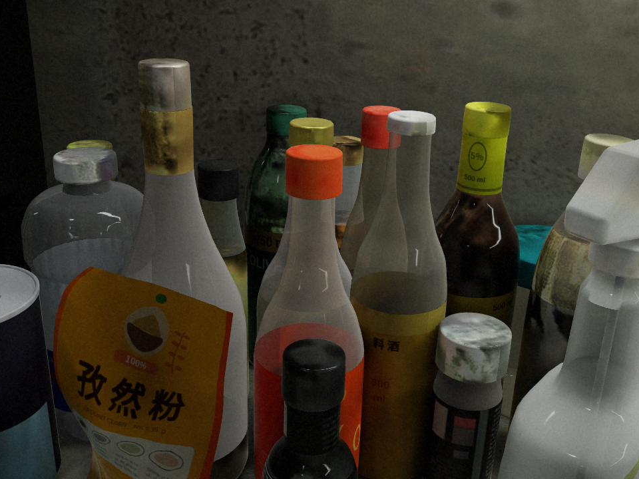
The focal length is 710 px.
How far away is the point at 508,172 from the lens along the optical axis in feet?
1.898

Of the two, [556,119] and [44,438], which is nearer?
[44,438]

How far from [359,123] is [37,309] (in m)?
0.288

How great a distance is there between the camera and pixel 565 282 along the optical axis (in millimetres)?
432

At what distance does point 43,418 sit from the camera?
0.480 m

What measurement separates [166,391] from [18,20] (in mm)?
323

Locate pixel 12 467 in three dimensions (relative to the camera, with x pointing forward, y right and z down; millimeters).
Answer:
(466, -196, 146)

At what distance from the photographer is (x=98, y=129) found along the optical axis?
659mm

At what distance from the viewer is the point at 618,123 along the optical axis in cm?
54.3

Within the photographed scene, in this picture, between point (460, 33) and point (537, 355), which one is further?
point (460, 33)

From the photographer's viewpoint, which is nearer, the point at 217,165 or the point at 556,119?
the point at 217,165

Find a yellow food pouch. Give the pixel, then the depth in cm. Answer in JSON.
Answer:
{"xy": [124, 349], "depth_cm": 43.6}

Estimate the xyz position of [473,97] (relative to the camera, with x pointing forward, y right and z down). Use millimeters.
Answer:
(564, 123, -113)

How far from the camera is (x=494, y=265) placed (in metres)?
0.463

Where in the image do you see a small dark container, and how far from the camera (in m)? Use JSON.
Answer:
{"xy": [461, 386], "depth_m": 0.438}

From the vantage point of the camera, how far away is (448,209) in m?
0.476

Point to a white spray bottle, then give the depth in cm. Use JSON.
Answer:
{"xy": [569, 426], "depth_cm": 33.1}

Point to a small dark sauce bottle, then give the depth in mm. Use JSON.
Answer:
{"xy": [312, 361], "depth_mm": 357}

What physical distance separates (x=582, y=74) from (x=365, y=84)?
0.169 metres

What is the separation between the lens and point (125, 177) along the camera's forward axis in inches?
26.39

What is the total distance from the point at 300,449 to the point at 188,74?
0.217 meters
